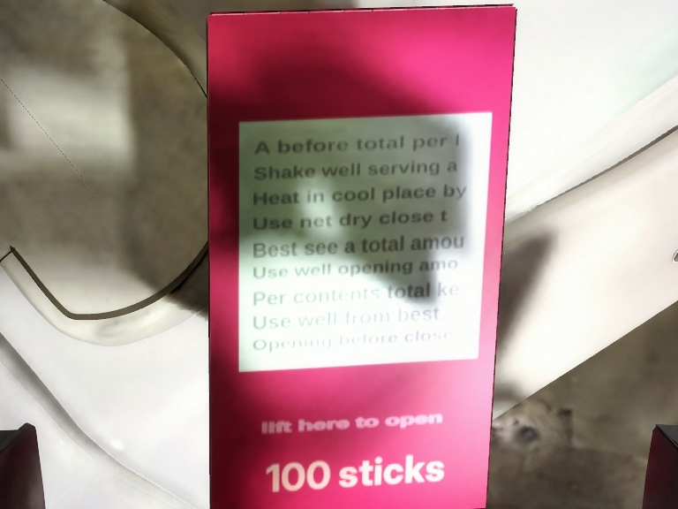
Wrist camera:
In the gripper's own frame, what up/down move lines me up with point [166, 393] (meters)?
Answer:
down by 0.072 m
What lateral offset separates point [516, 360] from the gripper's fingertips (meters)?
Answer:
right by 0.100 m
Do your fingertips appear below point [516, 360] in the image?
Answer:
yes
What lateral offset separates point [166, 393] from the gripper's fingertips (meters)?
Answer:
left by 0.082 m
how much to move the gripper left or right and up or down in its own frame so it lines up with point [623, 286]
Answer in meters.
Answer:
right by 0.156 m, down by 0.035 m
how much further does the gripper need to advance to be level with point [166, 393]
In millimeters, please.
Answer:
194 mm
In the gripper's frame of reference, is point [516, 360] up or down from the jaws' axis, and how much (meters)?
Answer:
down by 0.078 m
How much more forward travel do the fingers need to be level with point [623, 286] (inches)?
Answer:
9.9 in
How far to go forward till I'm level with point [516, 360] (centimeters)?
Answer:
25.4 cm
